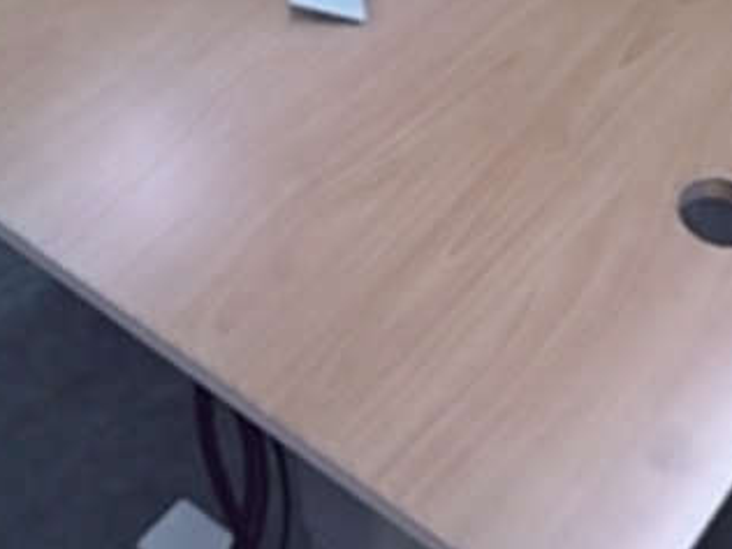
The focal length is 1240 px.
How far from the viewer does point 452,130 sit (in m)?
0.699

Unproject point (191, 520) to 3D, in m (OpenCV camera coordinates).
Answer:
(-0.153, 0.217, 1.136)

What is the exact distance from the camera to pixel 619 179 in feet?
2.222

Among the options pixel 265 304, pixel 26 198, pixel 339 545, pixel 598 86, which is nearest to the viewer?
pixel 265 304

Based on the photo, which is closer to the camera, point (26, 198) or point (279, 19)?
point (26, 198)

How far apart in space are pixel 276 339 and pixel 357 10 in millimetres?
232

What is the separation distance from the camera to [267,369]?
1.998 ft

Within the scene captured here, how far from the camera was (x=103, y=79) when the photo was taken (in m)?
0.722

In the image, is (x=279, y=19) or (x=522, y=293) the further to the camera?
(x=279, y=19)

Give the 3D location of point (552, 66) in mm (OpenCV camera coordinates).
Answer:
(110, -124, 729)

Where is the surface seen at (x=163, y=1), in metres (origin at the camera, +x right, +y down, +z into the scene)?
(-0.121, -0.165, 0.761)

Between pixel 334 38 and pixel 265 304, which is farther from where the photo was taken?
pixel 334 38

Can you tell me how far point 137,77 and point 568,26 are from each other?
25.7cm

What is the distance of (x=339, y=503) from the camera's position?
0.750 metres

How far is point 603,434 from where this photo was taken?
1.921 feet

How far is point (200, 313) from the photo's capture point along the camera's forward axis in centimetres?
62.8

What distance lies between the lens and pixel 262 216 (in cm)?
66.4

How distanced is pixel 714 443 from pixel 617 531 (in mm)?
68

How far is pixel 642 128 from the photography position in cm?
70.0

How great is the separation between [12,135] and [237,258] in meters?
0.150

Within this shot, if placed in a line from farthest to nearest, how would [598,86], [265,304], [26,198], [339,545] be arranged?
[339,545]
[598,86]
[26,198]
[265,304]

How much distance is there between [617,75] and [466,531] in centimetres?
30.4

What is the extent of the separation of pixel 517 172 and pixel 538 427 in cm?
15.8
